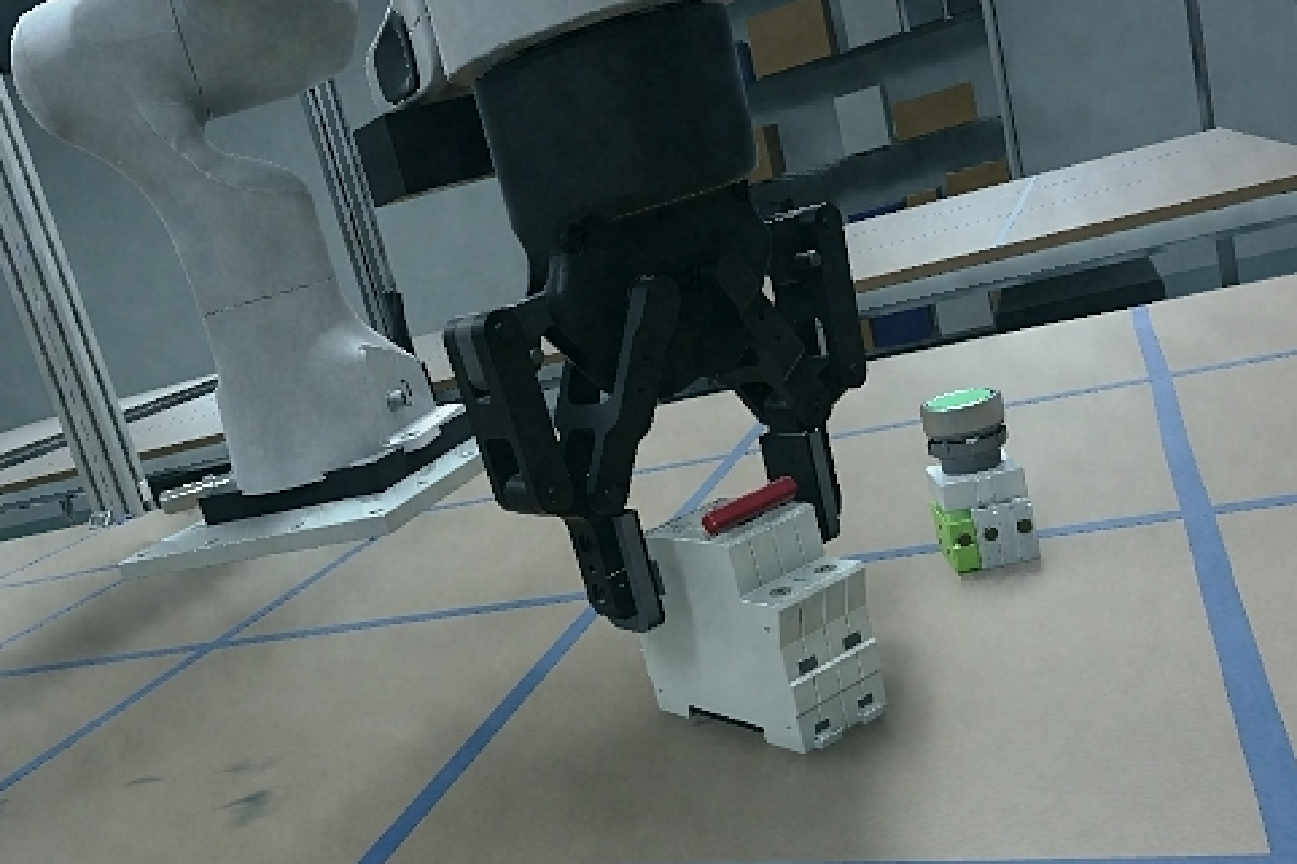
### With the gripper opened to 2 cm, will the push button switch fit between the fingers? Answer yes or no.
no

### Roughly how long would you say the push button switch is? I need it in centimetres. No need to be exact.
7 cm

### Which has the lower depth value, the push button switch or the white circuit breaker?
the white circuit breaker

### dist the push button switch at (970, 448) to the white circuit breaker at (746, 660)? I need it in centimetres. No need to be exact.
15 cm

